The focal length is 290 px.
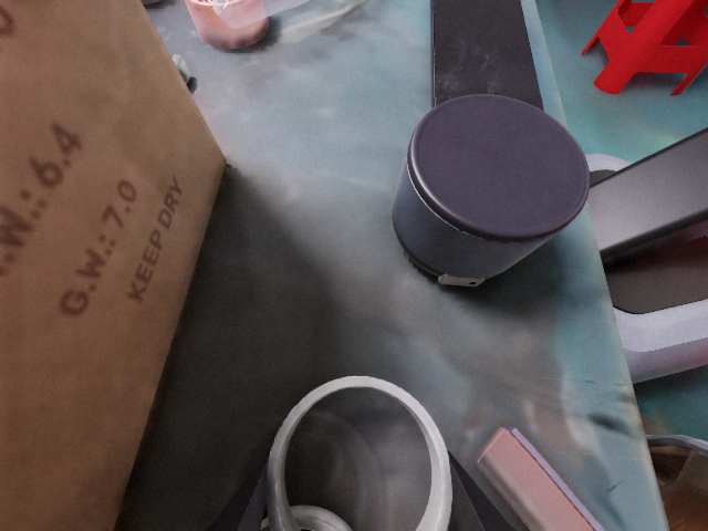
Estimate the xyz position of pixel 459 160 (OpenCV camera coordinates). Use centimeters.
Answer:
(4.2, -4.2, 11.5)

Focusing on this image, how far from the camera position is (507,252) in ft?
0.368

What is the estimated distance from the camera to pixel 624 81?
115.7cm

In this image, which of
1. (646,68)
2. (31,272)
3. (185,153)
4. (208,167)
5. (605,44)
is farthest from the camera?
(605,44)

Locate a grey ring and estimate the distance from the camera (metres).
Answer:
(443, 499), 0.085 metres

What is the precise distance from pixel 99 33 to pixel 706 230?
2.429 ft

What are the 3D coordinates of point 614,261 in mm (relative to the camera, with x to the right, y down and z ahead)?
(458, -7, 505)

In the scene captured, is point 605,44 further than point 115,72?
Yes

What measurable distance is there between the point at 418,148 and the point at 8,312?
0.132m

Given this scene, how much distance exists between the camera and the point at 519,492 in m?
0.114

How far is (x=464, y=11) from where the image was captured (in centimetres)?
22.9

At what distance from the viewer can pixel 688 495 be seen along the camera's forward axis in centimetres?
32.5

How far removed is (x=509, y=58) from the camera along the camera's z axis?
0.687 feet

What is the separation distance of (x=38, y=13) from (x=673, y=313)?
771mm

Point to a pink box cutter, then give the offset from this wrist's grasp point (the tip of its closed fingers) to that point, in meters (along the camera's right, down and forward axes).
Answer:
(522, 488), offset (0.066, 0.026, 0.017)

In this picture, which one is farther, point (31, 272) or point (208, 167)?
point (208, 167)

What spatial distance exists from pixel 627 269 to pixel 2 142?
74.7cm

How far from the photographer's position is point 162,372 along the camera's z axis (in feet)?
0.425

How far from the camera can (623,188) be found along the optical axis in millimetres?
470
